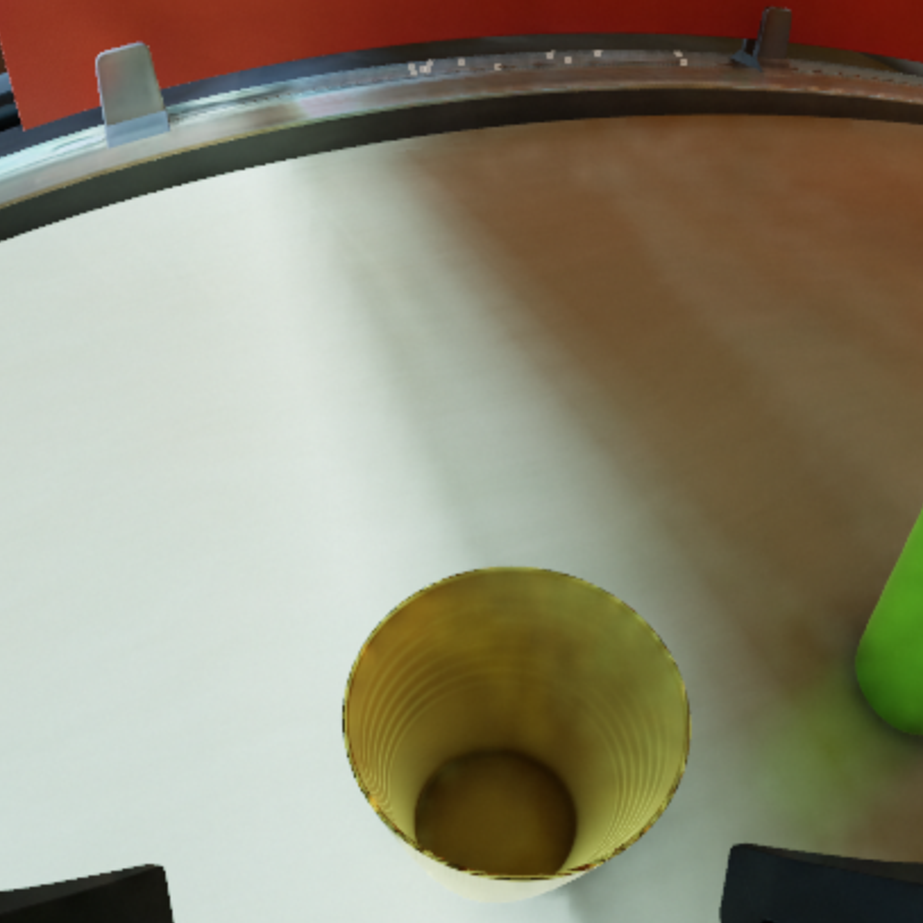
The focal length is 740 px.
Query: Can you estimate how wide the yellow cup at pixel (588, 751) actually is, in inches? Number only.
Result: 3.2
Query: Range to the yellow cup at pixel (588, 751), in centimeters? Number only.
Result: 20.9
